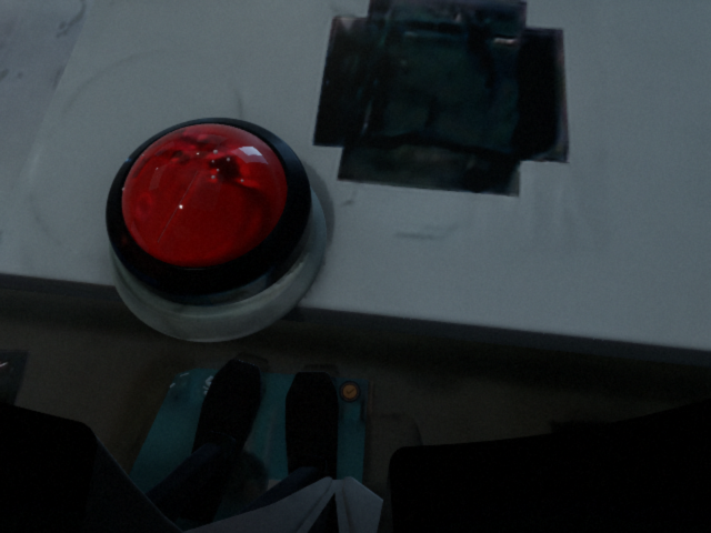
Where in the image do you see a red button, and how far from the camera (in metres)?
(242, 238), 0.271 metres

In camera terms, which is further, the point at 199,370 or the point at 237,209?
the point at 199,370

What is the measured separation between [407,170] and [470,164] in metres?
0.04

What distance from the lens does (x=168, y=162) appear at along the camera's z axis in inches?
10.60

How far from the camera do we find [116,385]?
1.04m

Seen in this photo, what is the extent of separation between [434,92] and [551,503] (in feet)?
1.20

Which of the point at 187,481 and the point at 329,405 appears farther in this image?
the point at 329,405

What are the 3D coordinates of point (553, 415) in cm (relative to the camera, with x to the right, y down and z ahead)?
(34.1, 25.7, 101.4)

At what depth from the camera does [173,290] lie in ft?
0.90

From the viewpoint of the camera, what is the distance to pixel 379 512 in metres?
0.06

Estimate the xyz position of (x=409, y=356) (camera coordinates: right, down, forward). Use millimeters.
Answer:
(97, 162, 1057)

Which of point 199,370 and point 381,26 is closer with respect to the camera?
point 381,26

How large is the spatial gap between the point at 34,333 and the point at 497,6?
39.73 inches

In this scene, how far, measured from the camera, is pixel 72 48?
0.38 m

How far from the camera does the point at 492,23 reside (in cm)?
38.9

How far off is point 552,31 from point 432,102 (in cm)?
10.0

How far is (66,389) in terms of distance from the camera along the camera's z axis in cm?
103.6

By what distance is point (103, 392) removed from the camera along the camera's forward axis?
1.03m
